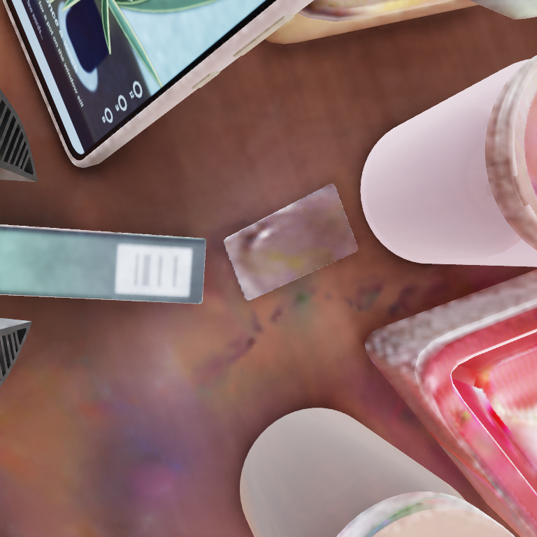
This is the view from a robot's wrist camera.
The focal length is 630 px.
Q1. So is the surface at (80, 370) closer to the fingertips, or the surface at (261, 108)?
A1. the surface at (80, 370)

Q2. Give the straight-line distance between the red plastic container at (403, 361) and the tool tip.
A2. approx. 13.0 cm

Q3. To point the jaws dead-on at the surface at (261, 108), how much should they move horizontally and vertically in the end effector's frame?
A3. right by 6.7 cm / up by 6.3 cm

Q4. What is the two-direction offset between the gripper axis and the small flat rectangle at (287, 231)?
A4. right by 7.8 cm / up by 1.1 cm

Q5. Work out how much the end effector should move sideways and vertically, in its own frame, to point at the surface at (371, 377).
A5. right by 11.5 cm / down by 5.4 cm

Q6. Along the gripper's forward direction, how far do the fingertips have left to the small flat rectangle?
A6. approx. 9.6 cm

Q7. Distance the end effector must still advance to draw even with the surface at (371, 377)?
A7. approx. 11.1 cm

